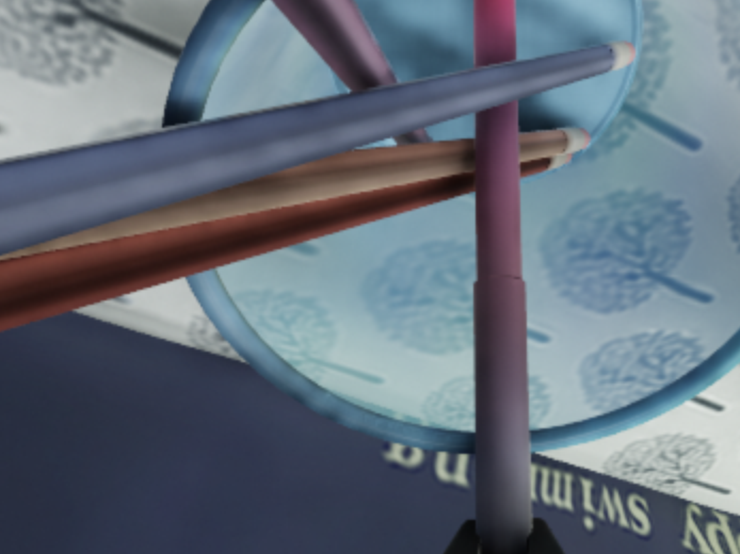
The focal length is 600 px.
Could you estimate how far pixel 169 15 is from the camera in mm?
166

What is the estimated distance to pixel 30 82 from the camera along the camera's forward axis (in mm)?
183

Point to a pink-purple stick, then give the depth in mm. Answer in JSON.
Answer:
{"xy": [493, 271], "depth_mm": 104}

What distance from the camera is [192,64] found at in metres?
0.071

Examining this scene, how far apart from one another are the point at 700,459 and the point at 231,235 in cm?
25.2

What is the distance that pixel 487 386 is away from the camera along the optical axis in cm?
9.9

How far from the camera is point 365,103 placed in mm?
77

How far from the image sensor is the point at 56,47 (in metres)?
0.176

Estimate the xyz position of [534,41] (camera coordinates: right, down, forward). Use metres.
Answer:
(0.045, -0.063, 0.152)

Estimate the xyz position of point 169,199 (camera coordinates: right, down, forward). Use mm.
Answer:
(-17, -7, 61)

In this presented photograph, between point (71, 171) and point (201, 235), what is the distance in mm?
25

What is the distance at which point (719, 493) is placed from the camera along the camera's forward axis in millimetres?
261

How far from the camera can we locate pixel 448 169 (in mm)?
111
